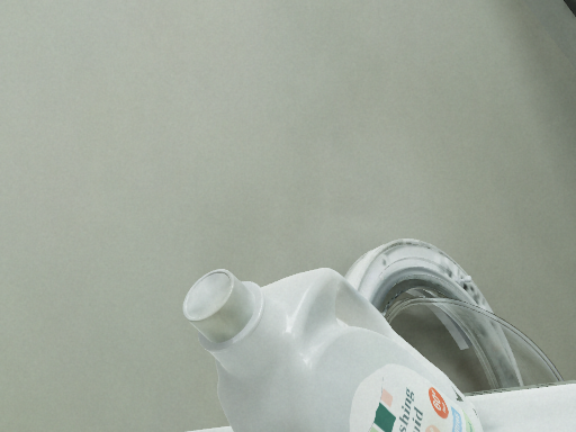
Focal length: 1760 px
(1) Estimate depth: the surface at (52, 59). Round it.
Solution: about 199 centimeters
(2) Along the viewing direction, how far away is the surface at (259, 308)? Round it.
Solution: about 124 centimeters
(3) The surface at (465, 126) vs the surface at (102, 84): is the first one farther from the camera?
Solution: yes
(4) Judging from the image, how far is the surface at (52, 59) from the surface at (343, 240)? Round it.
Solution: about 54 centimeters
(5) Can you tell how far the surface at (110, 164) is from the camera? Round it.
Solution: about 203 centimeters
